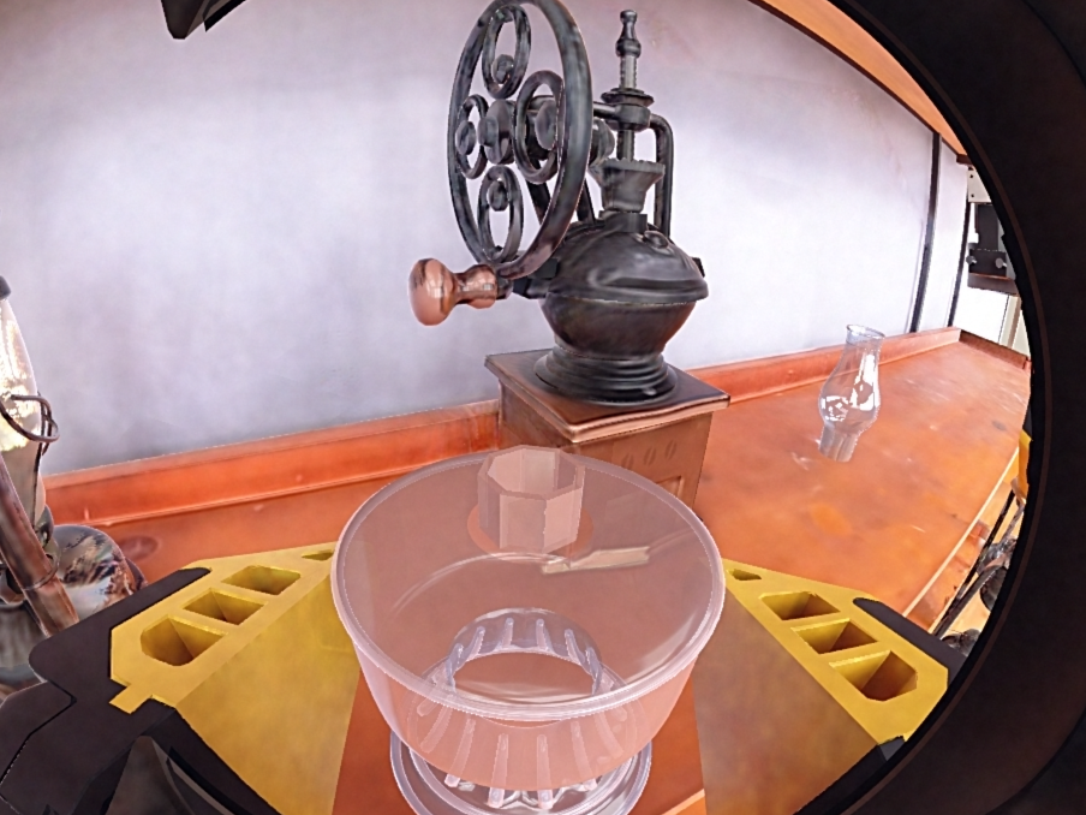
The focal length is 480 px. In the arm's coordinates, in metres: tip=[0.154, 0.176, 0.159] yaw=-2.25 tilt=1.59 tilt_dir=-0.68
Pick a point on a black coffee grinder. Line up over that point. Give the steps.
Black coffee grinder: at (614, 334)
Where the gripper would land: (524, 758)
Error right in the picture ≈ 0.030 m
Error up in the picture ≈ 0.112 m
Picture right, in the arm's axes = (cos(yaw), sin(yaw)) = (cos(-2.25), sin(-2.25)) = (-0.628, -0.778)
Picture up, in the arm's axes = (-sin(yaw), cos(yaw)) = (0.778, -0.628)
Move = error right * picture right + error up * picture up = 0.030 * (-0.628, -0.778) + 0.112 * (0.778, -0.628) = (0.068, -0.094) m
Goal = tip + move = (0.154, 0.176) + (0.068, -0.094) = (0.222, 0.082) m
Distance to move = sqrt(0.068^2 + (-0.094)^2) = 0.116 m
Lined up already (within 0.02 m)? 0.116 >= 0.02, so no
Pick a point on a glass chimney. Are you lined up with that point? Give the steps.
Glass chimney: at (859, 390)
Where the gripper would land: (524, 758)
Error right in the picture ≈ 0.229 m
Error up in the picture ≈ 0.199 m
Picture right, in the arm's axes = (cos(yaw), sin(yaw)) = (cos(-2.25), sin(-2.25)) = (-0.628, -0.778)
Picture up, in the arm's axes = (-sin(yaw), cos(yaw)) = (0.778, -0.628)
Move = error right * picture right + error up * picture up = 0.229 * (-0.628, -0.778) + 0.199 * (0.778, -0.628) = (0.011, -0.303) m
Goal = tip + move = (0.154, 0.176) + (0.011, -0.303) = (0.165, -0.127) m
Distance to move = sqrt(0.011^2 + (-0.303)^2) = 0.303 m
Lined up (within 0.02 m)? 0.303 >= 0.02, so no
